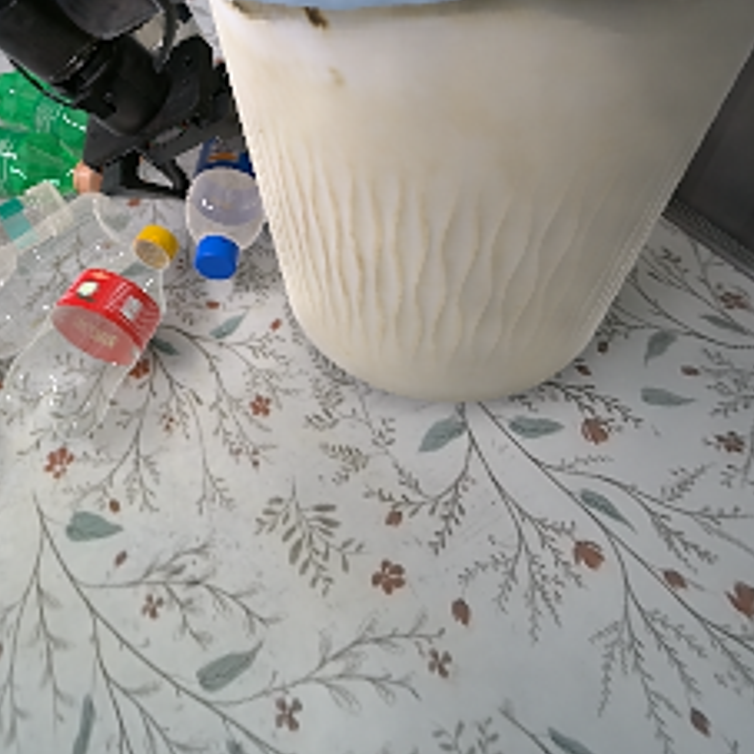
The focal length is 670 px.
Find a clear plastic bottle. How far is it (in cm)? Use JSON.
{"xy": [48, 380], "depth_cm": 37.9}
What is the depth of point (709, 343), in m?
0.43
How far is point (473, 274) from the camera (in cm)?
30.6
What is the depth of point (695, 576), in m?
0.34
